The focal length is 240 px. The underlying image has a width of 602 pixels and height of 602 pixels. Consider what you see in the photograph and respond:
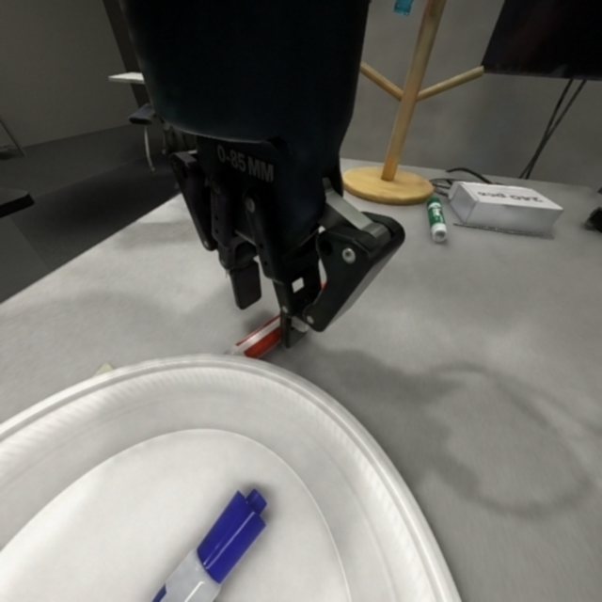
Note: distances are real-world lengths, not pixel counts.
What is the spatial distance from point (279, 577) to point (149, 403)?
0.101m

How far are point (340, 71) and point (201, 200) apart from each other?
0.362ft

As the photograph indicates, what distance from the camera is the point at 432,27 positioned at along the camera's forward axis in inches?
11.95

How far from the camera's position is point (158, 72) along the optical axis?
66 millimetres

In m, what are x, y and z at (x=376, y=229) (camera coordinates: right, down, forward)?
(0.027, -0.026, 0.085)

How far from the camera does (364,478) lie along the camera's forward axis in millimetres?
108

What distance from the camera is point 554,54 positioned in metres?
0.440

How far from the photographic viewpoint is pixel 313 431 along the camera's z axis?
4.86 inches

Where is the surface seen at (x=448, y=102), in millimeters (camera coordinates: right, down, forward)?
(538, -727, 873)

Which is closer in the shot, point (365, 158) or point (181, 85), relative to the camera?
point (181, 85)

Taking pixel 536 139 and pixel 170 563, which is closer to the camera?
pixel 170 563

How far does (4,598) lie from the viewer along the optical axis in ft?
0.303

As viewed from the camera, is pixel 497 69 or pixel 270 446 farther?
pixel 497 69

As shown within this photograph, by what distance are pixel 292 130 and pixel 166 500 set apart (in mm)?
165

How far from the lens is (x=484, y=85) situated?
82.4 cm

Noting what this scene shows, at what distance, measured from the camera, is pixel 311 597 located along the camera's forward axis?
9.6 cm

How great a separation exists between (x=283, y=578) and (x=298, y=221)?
14.7cm
